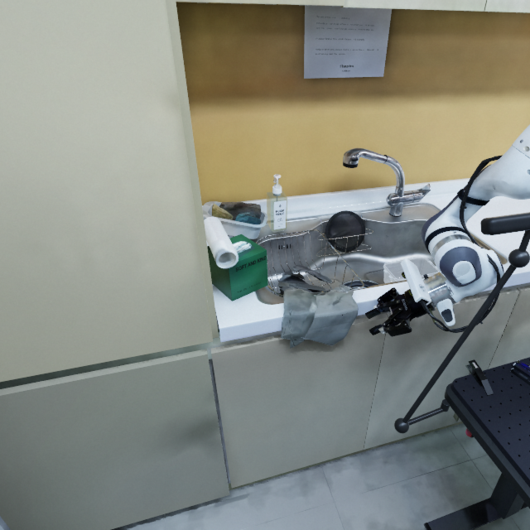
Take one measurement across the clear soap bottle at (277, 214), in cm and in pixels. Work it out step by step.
Real span ≈ 14.2 cm
Edge pixels: (277, 193), (277, 231)
Apparent span = 231 - 193 = 38 px
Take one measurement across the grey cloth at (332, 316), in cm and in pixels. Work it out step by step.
Real span ≈ 18.2 cm
Edge pixels: (323, 343), (344, 284)
Apparent span = sqrt((344 - 323)^2 + (343 - 284)^2) = 63 px
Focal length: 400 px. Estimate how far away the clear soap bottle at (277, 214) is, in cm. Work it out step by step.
Distance from the camera = focal length * real span / apparent span = 400 * 14.2 / 38 = 149.5 cm
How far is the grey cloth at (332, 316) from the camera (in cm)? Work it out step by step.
Distance from the camera = focal length * real span / apparent span = 400 * 18.2 / 63 = 115.6 cm
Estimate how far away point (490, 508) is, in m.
1.417
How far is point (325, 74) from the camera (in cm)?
135.5
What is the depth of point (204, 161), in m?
1.391
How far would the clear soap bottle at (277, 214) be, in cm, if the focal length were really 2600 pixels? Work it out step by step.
Distance from the camera = focal length * real span / apparent span = 2600 * 14.2 / 38 = 971.6 cm
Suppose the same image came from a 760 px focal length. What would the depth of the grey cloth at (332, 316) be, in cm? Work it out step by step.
Distance from the camera = focal length * real span / apparent span = 760 * 18.2 / 63 = 219.6 cm
